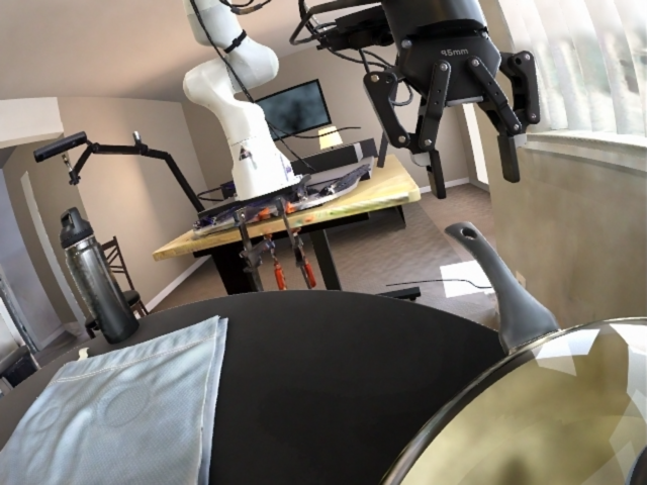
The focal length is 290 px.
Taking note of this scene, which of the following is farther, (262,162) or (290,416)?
(262,162)

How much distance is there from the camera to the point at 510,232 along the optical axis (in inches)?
39.32

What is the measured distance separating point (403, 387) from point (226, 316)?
1.091ft

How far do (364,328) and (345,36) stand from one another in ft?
1.058

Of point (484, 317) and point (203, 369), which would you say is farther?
point (484, 317)

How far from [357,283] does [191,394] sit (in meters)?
1.832

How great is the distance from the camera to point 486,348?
9.58 inches

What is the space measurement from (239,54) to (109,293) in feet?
1.950

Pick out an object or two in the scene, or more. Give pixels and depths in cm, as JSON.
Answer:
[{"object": "dark gray bottle", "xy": [123, 323], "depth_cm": 47.5}, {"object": "frying pan", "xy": [518, 315], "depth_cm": 17.9}]

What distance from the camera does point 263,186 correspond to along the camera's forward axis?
684 mm

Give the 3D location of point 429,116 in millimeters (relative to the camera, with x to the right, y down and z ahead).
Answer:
(74, -88, 184)

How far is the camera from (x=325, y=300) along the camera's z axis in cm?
43.5

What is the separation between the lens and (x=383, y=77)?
17.8 centimetres

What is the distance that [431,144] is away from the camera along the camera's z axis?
7.56 inches

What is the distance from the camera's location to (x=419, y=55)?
171 mm

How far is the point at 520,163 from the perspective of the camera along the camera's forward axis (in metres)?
0.770

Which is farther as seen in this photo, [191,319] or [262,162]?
[262,162]

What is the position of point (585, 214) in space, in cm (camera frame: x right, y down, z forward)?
(60.9, -6.5, 48.9)
